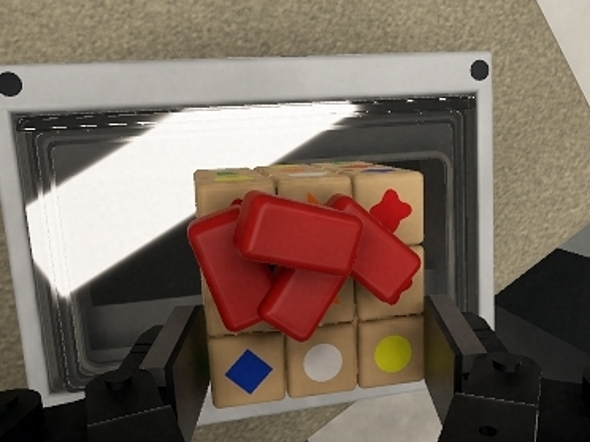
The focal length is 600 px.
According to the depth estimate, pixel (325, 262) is 12.3 cm from the camera.
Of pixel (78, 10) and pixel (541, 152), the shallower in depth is pixel (78, 10).
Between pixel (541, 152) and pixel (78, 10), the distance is 26.7 cm.
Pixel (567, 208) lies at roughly 36.1 cm from the camera.
